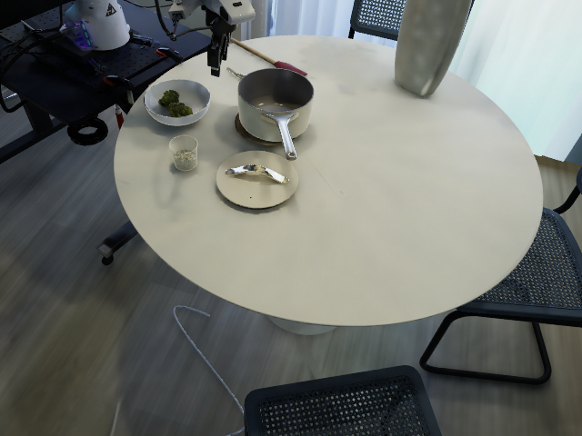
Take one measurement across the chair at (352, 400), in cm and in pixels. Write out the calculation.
Real size ≈ 44.8 cm
Edges: (244, 400), (428, 400)
Size in the image = 428 - 244 = 184 px
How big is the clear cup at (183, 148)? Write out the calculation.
Real size ≈ 8.8 cm
Edges: (183, 135), (183, 170)
Size in the image = 170 - 135 = 35 px
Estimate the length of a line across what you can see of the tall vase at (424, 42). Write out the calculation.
Real size ≈ 17.6 cm
Edges: (398, 36), (456, 50)
Size in the image = √((456 - 398)² + (50 - 36)²) = 60 px
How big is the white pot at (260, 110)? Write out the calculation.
Real size ≈ 20.2 cm
Edges: (237, 96), (309, 122)
Size in the image = √((309 - 237)² + (122 - 96)²) = 77 px
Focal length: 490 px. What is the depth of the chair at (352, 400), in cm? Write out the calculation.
Depth = focal length · real size / size in the image = 490 · 44.8 / 184 = 119.3 cm
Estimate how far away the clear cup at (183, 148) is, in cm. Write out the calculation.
Depth = focal length · real size / size in the image = 490 · 8.8 / 35 = 123.2 cm
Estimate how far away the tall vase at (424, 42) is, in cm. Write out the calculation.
Depth = focal length · real size / size in the image = 490 · 17.6 / 60 = 143.7 cm
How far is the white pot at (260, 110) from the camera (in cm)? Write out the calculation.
Depth = focal length · real size / size in the image = 490 · 20.2 / 77 = 128.5 cm
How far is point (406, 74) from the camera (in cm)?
147.0
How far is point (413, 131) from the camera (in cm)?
138.3
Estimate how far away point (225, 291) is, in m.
0.998
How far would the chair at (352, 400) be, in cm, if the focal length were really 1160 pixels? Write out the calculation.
Depth = focal length · real size / size in the image = 1160 · 44.8 / 184 = 282.4 cm
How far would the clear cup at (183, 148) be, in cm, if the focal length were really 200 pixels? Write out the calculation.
Depth = focal length · real size / size in the image = 200 · 8.8 / 35 = 50.3 cm
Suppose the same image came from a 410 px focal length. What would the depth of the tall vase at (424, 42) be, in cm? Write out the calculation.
Depth = focal length · real size / size in the image = 410 · 17.6 / 60 = 120.3 cm
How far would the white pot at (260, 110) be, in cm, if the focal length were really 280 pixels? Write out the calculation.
Depth = focal length · real size / size in the image = 280 · 20.2 / 77 = 73.5 cm
